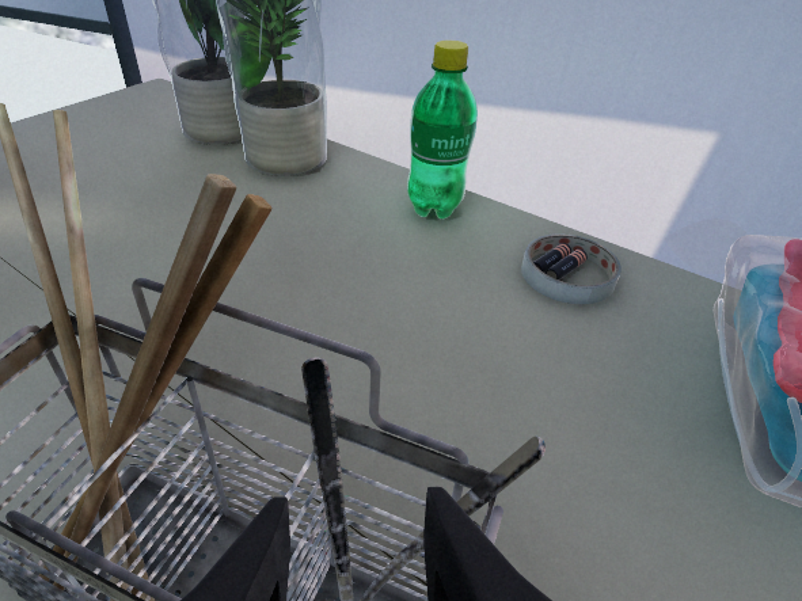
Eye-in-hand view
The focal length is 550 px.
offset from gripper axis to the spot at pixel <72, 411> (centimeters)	left by 20, down by 14
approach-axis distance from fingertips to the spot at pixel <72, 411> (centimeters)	25
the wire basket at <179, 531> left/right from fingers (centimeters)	left by 10
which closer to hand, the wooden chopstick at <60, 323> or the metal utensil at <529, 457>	metal utensil
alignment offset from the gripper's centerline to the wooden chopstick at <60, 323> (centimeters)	left by 13, down by 2
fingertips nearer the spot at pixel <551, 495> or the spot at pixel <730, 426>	spot at pixel <551, 495>
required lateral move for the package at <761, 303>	right
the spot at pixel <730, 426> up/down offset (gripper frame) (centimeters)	down by 15
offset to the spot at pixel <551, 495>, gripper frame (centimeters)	right by 12, down by 16, forward by 18
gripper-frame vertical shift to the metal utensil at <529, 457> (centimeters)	down by 3
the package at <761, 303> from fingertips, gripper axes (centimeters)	right by 25, down by 5, forward by 23
